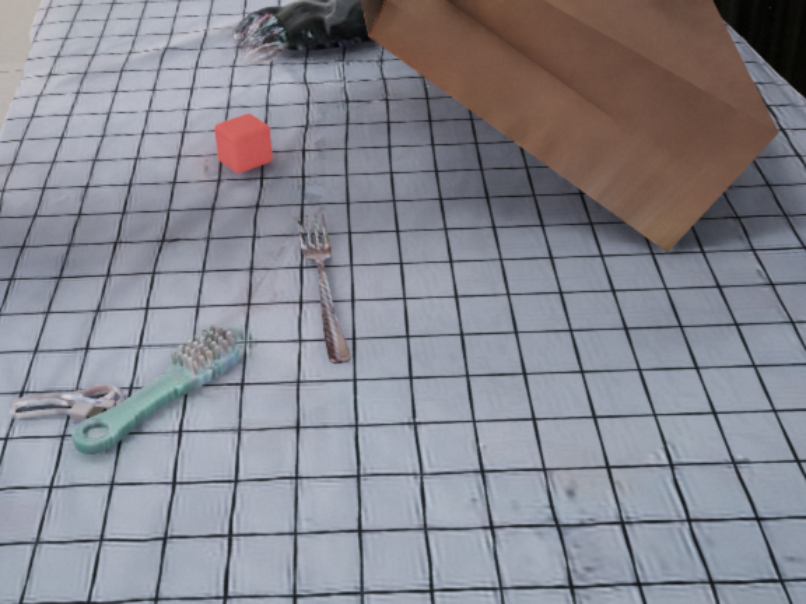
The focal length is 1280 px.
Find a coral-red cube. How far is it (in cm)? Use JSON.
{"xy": [248, 141], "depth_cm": 110.5}
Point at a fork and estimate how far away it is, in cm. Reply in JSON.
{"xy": [332, 332], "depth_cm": 90.9}
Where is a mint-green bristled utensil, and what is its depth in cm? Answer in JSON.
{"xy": [160, 390], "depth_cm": 85.5}
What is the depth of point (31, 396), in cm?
86.7
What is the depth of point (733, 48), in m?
1.029
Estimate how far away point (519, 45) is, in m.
0.916
